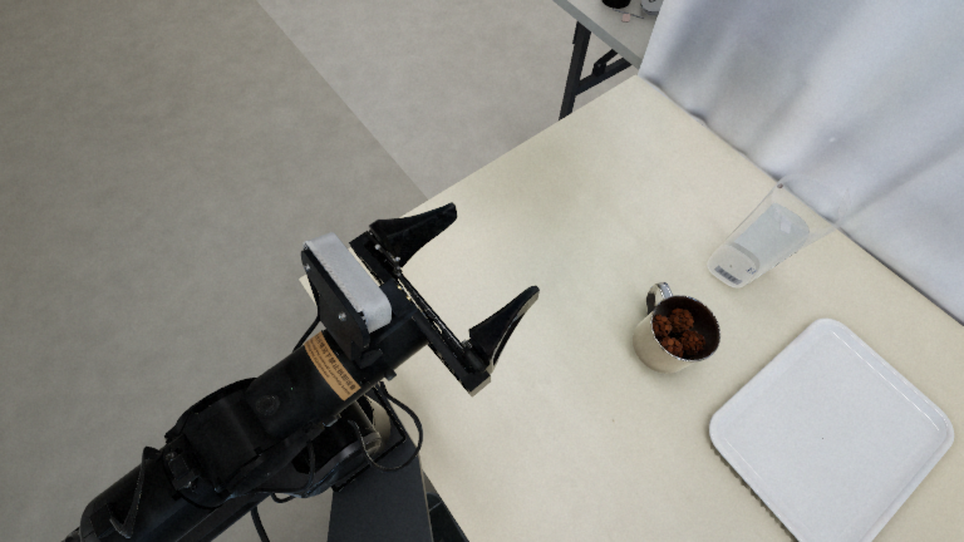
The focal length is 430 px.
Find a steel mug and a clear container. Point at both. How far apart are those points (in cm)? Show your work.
Steel mug: at (712, 329), depth ≈ 53.0 cm
Clear container: at (768, 226), depth ≈ 50.3 cm
Difference in the image plane ≈ 13.4 cm
Depth difference = 53.0 − 50.3 = 2.7 cm
Total distance = √(difference in the image plane² + depth difference²) = √(13.4² + 2.7²) = 13.7 cm
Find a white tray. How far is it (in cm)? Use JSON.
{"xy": [810, 420], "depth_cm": 54.4}
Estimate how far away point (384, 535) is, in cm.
46.7
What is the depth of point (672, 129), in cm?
75.2
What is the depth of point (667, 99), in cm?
78.2
